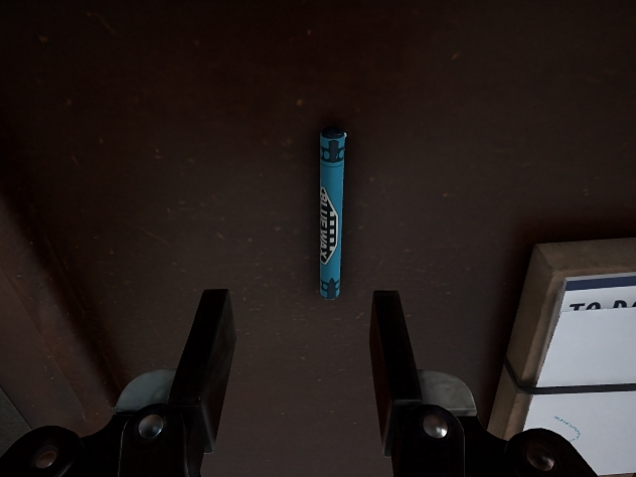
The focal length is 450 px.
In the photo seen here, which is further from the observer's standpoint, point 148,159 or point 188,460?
point 148,159

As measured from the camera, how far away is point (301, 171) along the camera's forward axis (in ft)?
0.54

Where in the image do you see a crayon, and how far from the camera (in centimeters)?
[327,250], 17.6 centimeters

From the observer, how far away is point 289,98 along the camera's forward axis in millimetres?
150

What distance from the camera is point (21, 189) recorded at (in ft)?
0.55

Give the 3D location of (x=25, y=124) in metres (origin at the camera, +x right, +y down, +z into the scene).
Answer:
(-0.101, -0.039, 0.155)

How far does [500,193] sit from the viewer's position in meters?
0.17

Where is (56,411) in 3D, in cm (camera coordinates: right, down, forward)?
(-12.3, 8.1, 21.2)

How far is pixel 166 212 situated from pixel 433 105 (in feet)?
0.35

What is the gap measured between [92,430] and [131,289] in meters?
0.09

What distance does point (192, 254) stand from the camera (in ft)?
0.62

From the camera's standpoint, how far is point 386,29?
0.14 m

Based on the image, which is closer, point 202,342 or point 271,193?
point 202,342

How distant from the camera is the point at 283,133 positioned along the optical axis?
157mm

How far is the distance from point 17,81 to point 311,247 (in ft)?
0.38

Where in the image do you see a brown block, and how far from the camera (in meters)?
(557, 268), 0.171 meters

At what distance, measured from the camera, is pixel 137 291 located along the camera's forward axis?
20.0 centimetres

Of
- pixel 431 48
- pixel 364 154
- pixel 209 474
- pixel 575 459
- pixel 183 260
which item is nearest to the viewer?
pixel 575 459

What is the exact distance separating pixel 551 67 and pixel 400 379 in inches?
4.42
